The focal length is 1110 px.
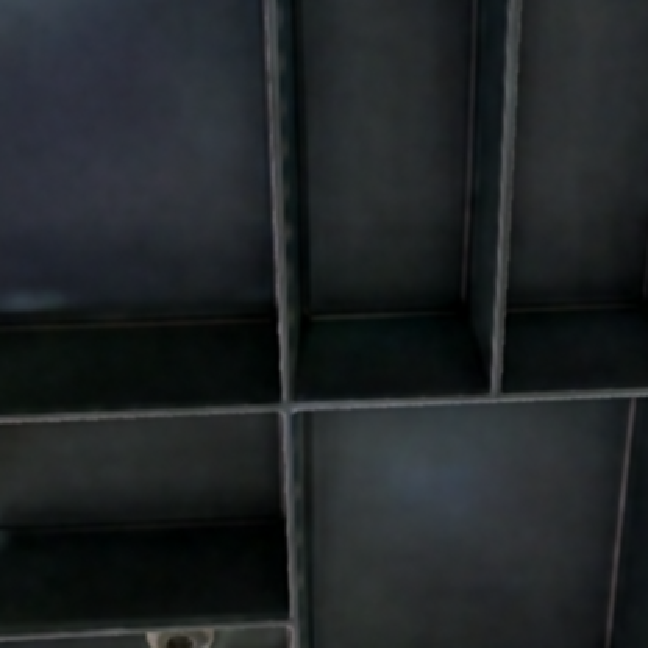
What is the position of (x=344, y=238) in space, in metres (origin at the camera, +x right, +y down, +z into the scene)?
(0.005, -0.021, 0.264)

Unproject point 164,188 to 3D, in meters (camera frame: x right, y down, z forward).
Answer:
(-0.037, -0.032, 0.256)

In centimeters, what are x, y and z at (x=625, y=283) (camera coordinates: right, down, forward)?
(7.4, -1.0, 27.1)

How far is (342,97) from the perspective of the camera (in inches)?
9.70

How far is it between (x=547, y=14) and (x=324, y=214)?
2.70 inches

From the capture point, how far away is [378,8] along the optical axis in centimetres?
23.6

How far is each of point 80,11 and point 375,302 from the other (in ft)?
0.318

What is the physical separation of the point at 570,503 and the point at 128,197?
0.144 m

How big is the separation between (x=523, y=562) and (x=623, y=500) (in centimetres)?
3.3

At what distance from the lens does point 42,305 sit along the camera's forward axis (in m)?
0.270

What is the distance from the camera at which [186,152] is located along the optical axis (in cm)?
25.2

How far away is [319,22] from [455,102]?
3.6 centimetres

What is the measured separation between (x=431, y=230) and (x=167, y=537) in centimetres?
10.8

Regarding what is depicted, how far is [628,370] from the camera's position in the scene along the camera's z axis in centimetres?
24.9

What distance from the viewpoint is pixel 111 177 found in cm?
25.4

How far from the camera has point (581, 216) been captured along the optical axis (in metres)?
0.262

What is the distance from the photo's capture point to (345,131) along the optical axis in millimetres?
250

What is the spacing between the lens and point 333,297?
0.891 ft
